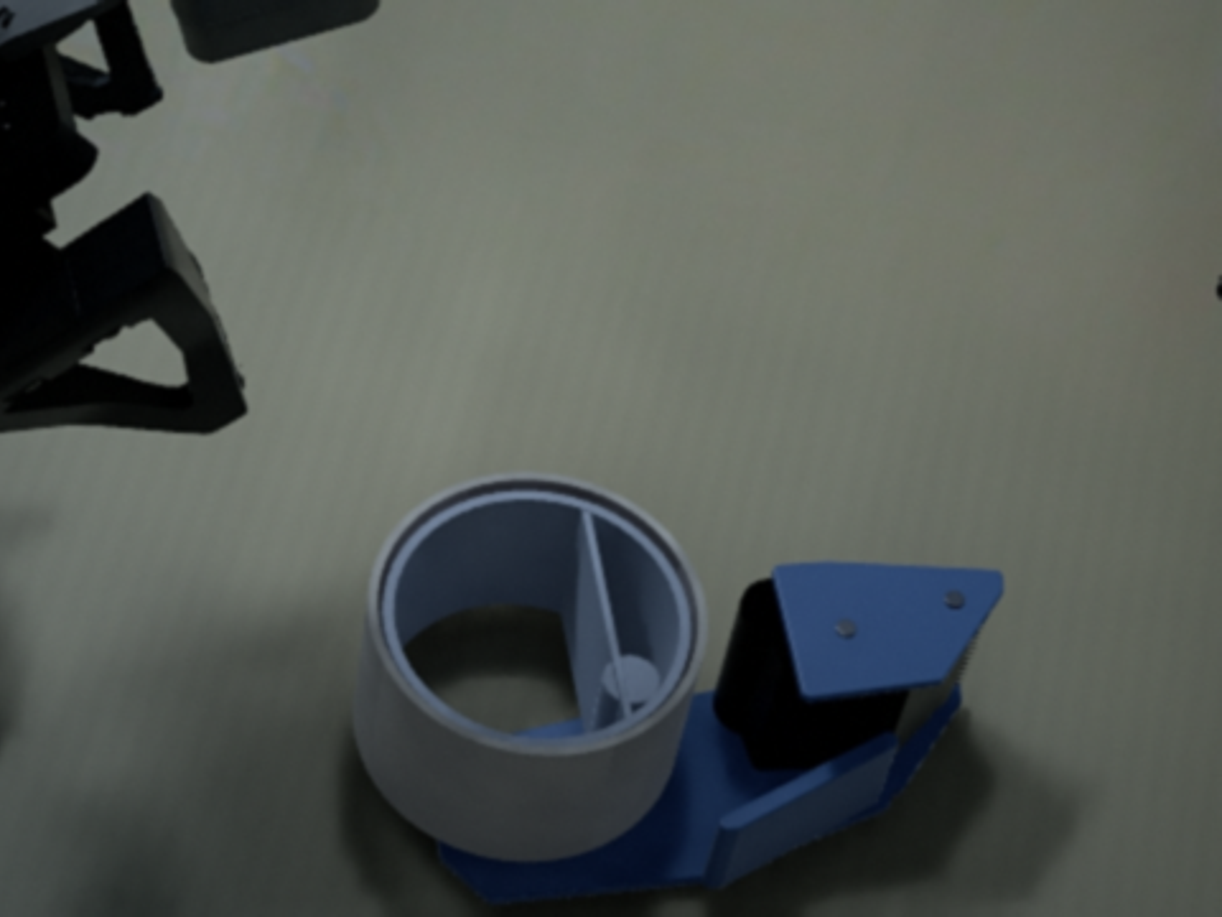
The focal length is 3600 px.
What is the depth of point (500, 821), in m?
0.848
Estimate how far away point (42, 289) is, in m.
0.718
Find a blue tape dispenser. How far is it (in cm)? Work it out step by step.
Location: (884, 676)
Opposite edges: (572, 896), (979, 568)
Apparent span = sqrt((979 - 572)^2 + (896 - 568)^2) = 523 px
Physical span ≈ 12.5 cm
Depth = focal length * physical span / apparent span = 3600 * 12.5 / 523 = 86.0 cm
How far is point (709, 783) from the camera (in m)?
0.880
